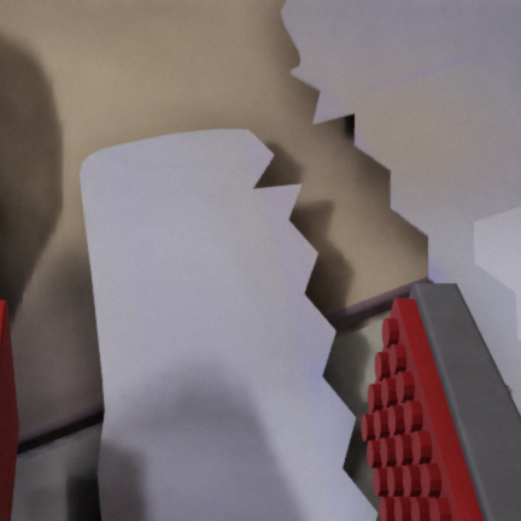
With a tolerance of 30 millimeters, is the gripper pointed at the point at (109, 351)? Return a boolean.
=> true
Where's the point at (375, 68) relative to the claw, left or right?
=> Right, judging by the image.
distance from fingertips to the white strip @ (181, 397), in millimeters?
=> Around 22 millimeters, I'd say.
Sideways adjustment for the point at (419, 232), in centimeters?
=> For the point at (419, 232): 3.8 centimeters right.
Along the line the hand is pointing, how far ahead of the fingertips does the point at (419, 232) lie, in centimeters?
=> Estimated 4.6 centimeters.
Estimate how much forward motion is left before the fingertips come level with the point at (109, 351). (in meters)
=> I'd say 0.020 meters.
